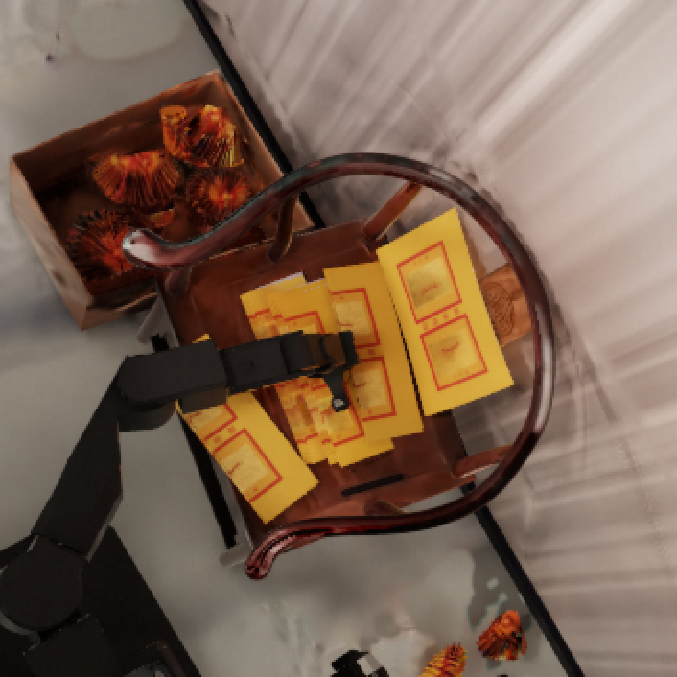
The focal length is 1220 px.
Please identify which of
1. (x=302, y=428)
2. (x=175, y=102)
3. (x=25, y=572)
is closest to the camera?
(x=25, y=572)

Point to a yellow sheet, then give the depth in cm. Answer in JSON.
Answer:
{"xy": [373, 386], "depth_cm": 233.8}

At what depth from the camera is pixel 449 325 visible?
2296 millimetres

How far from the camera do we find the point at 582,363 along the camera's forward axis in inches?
83.01

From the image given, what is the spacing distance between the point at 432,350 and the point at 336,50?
0.591 metres

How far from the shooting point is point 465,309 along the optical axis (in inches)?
88.70

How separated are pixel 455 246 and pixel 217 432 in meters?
0.548

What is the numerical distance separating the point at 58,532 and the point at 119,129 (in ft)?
3.357

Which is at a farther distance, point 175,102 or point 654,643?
point 175,102

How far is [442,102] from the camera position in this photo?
2123 mm

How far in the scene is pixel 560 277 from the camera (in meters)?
2.039

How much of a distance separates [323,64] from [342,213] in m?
0.377

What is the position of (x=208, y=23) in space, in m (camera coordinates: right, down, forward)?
(-0.285, -0.703, 2.890)

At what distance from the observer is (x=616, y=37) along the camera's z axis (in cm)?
163.1

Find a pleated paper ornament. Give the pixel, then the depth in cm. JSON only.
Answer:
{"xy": [213, 139], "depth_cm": 253.3}

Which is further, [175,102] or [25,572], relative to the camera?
[175,102]

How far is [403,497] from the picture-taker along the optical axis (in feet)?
7.656

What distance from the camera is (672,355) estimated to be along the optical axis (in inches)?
72.87

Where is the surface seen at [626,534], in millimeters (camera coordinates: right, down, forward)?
(544, 369, 2258)
